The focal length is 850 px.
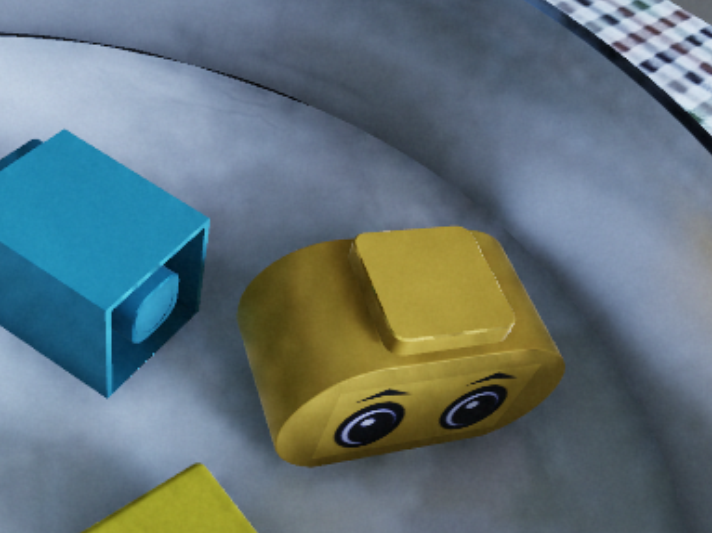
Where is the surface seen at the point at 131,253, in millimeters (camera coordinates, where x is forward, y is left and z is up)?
(166, 44, 3)

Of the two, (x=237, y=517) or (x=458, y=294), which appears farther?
(x=458, y=294)

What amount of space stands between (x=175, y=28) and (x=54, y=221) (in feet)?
0.333

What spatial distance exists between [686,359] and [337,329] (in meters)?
0.087

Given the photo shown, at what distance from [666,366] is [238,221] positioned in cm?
11.2

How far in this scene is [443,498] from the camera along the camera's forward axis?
0.597 ft

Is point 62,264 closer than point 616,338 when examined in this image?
Yes

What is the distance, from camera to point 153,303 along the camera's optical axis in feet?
0.572

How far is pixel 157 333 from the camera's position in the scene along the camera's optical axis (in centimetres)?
19.2

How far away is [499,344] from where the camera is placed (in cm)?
16.6

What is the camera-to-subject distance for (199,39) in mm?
251

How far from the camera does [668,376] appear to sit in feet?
0.660

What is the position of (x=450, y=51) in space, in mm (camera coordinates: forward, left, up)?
(227, -25, 57)

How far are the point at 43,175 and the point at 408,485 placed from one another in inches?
3.95

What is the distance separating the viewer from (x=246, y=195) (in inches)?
9.00

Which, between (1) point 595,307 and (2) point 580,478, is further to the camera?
(1) point 595,307

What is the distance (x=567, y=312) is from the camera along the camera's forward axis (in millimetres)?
227
